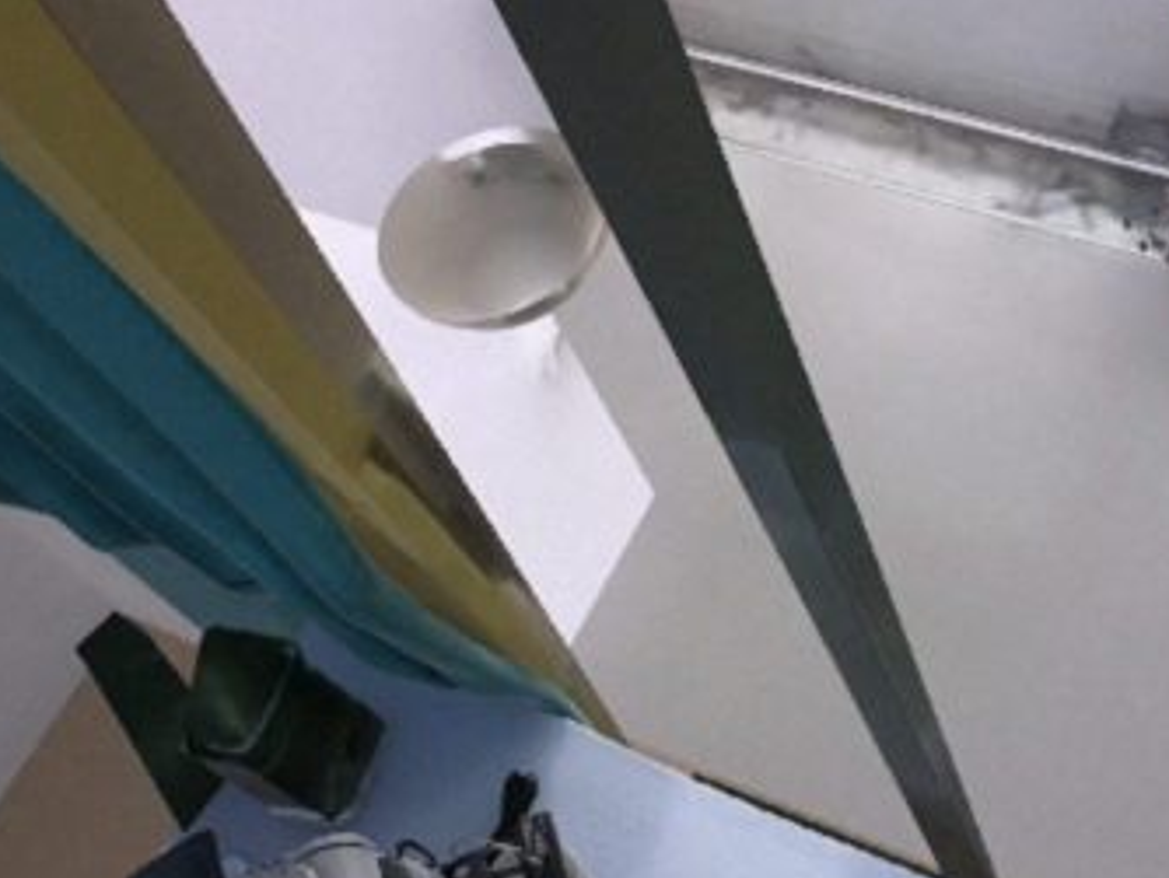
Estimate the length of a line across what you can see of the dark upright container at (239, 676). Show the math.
True size ≈ 15.0 cm
Edge pixels: (234, 785), (315, 668)
Size in the image = √((315 − 234)² + (785 − 668)²) = 142 px
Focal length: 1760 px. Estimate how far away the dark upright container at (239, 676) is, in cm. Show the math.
Depth = focal length × true size / size in the image = 1760 × 15.0 / 142 = 185.9 cm
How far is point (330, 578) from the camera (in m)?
1.590
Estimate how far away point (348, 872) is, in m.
1.486
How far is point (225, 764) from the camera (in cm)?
185.9
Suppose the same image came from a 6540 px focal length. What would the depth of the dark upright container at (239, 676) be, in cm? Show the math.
Depth = focal length × true size / size in the image = 6540 × 15.0 / 142 = 690.8 cm
